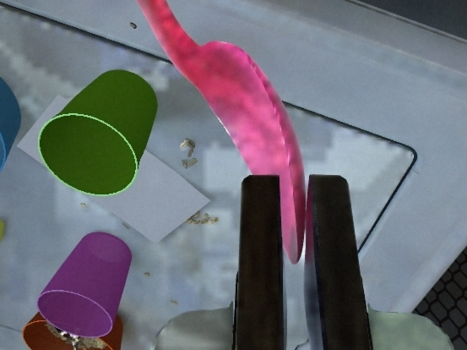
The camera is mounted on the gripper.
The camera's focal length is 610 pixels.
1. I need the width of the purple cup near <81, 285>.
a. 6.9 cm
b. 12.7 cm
a
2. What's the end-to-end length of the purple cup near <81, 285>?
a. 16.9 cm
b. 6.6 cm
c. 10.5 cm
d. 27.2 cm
c
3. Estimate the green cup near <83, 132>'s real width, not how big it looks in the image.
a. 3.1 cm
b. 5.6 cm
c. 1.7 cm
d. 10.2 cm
d
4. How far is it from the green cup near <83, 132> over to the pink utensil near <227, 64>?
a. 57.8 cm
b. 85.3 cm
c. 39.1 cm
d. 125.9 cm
c
